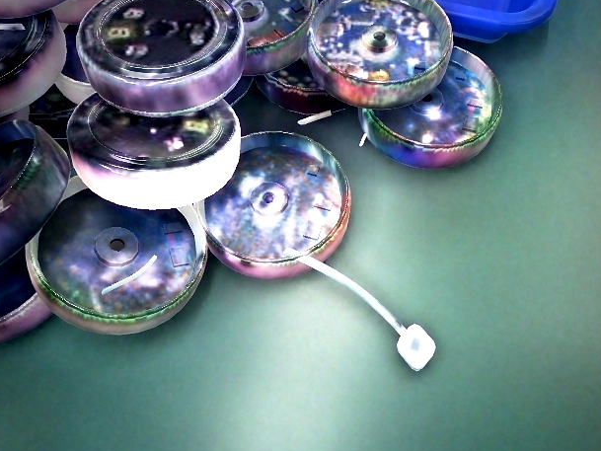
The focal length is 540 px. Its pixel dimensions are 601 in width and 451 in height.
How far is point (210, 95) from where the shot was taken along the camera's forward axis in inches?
8.05

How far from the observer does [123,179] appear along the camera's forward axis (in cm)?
18.6

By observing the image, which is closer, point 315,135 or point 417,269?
point 417,269

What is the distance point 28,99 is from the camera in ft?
0.70

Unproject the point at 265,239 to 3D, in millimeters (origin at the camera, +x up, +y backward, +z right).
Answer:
(-6, -217, -14)

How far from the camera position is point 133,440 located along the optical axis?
0.19m

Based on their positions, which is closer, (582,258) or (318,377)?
(318,377)

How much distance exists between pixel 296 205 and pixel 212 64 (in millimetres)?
64

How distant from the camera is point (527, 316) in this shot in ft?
0.69

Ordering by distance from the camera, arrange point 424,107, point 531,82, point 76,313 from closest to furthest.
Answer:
point 76,313, point 424,107, point 531,82

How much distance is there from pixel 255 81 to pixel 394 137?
0.08 metres

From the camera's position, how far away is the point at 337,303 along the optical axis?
0.22m

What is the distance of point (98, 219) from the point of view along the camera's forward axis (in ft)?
0.68

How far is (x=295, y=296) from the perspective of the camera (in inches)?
8.55

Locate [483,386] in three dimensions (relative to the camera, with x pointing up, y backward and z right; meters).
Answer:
(-0.059, -0.200, 0.067)

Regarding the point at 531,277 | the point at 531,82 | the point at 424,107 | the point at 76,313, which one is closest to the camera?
the point at 76,313

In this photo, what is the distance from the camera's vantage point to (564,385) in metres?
0.20

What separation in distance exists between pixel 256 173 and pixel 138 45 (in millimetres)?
67

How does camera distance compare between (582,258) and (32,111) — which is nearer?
(582,258)

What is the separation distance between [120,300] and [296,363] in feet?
0.22

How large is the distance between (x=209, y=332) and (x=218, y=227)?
42 mm

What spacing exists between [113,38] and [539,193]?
0.19 meters

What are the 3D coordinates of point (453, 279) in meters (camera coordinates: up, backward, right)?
(-0.022, -0.220, 0.062)
